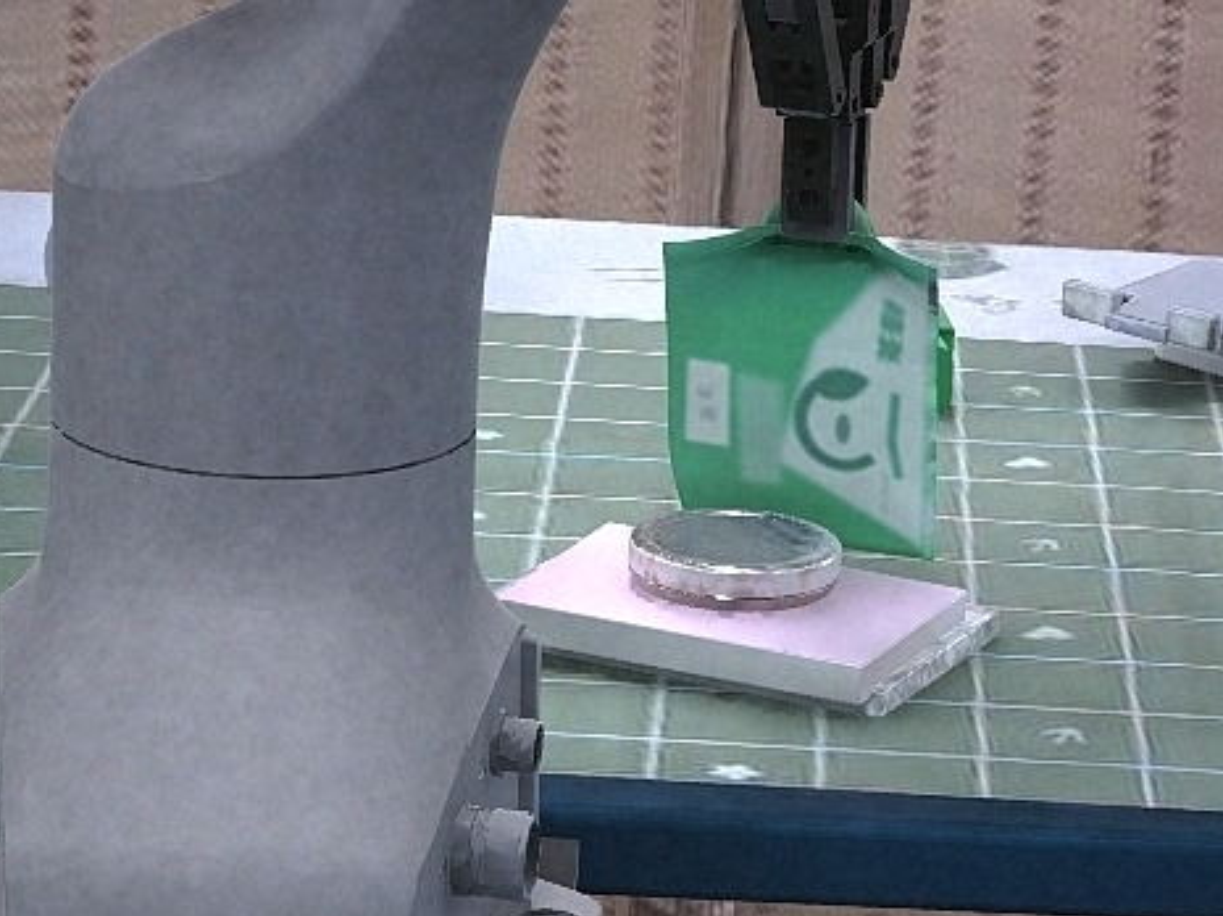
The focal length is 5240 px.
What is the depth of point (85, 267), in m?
1.31
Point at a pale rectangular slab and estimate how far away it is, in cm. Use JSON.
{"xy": [874, 654], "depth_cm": 158.5}
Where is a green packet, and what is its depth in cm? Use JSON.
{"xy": [800, 367], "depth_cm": 166.7}
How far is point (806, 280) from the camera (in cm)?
166.0
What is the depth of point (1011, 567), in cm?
174.0
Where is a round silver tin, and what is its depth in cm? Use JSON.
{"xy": [656, 590], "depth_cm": 162.5}
